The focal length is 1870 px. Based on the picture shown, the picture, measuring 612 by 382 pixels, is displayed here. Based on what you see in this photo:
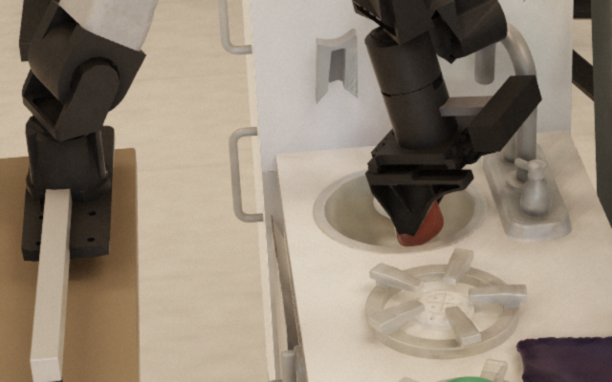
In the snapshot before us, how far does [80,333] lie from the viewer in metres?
1.417

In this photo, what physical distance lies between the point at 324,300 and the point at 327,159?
9.89 inches

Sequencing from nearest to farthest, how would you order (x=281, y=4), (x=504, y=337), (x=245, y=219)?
(x=504, y=337) < (x=281, y=4) < (x=245, y=219)

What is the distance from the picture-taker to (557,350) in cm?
152.3

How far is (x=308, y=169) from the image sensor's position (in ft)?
5.973

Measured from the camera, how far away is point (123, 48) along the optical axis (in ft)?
4.836

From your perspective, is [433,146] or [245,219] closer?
[433,146]

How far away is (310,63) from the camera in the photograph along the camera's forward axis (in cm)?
180.4

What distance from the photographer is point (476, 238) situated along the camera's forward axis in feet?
5.566

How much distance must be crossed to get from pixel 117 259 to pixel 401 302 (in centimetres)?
25.8

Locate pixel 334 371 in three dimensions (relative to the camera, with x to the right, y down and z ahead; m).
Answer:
(0.023, 0.147, 1.529)

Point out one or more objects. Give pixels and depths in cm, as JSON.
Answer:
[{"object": "tap handle", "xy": [536, 201], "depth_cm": 168.6}, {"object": "cupboard door", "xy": [288, 324], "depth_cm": 171.3}]

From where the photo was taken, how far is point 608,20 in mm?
1875

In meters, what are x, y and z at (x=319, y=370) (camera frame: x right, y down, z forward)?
(0.011, 0.147, 1.531)

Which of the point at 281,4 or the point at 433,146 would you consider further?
the point at 281,4

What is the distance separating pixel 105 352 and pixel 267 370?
949 millimetres

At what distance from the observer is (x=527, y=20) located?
1801mm

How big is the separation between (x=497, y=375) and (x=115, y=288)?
30.8 cm
